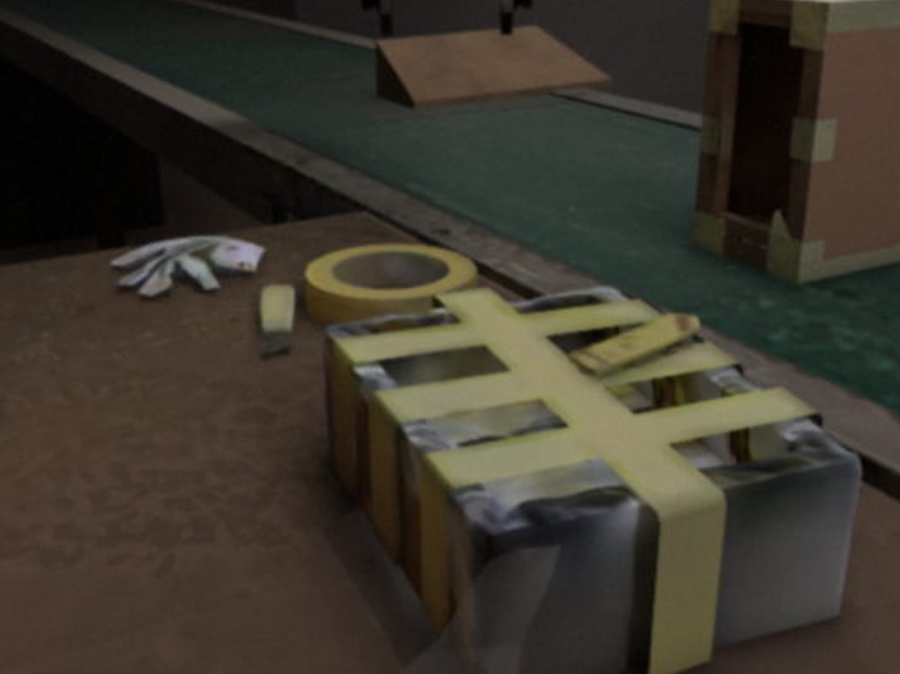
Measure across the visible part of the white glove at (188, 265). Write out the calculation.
True size ≈ 9.5 cm
Opposite edges: (127, 274), (261, 255)
Size in the image = sqrt((261 - 127)^2 + (274 - 255)^2) = 135 px
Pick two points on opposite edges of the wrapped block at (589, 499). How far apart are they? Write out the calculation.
True size ≈ 19.7 cm
Opposite edges: (359, 503), (865, 496)
Size in the image = sqrt((865 - 359)^2 + (503 - 496)^2) = 506 px
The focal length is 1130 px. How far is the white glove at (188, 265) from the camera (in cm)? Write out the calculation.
Distance from the camera = focal length * true size / size in the image = 1130 * 9.5 / 135 = 79.5 cm
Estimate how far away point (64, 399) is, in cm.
61.6
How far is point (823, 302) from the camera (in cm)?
72.2
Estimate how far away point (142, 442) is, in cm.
56.7
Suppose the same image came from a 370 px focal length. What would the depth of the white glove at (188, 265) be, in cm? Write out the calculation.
Distance from the camera = focal length * true size / size in the image = 370 * 9.5 / 135 = 26.0 cm
